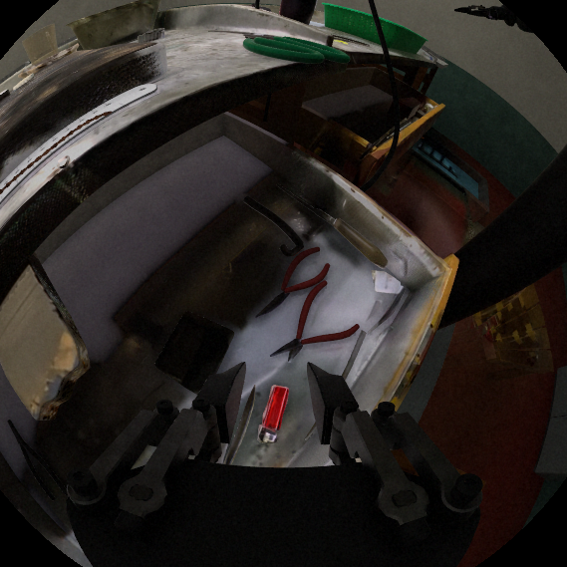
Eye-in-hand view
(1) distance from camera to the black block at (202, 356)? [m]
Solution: 0.257 meters
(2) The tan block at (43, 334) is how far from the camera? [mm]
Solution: 67 millimeters
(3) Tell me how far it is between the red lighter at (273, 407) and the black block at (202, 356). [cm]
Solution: 10.1 centimeters
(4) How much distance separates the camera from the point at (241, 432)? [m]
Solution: 0.245 meters
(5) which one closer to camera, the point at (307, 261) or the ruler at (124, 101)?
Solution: the ruler at (124, 101)
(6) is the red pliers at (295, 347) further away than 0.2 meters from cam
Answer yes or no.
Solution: yes
